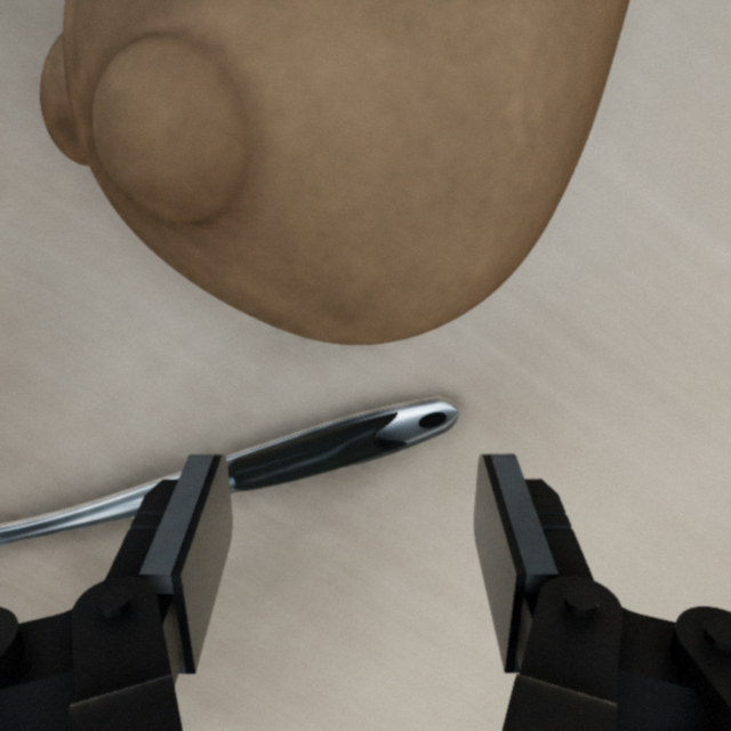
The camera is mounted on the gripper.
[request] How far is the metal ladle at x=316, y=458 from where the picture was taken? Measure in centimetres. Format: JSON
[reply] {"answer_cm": 27.6}
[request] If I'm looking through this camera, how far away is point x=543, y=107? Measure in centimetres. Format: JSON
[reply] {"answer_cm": 15.5}
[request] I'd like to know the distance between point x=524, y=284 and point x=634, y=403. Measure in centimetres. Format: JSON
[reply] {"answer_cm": 6.7}
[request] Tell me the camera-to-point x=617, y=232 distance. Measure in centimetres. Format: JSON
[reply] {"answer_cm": 27.1}
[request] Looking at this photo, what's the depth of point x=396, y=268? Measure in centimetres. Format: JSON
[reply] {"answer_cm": 16.5}
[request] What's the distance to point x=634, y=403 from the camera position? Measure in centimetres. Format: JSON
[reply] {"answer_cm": 28.9}
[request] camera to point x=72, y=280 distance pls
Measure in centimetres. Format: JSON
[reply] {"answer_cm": 27.6}
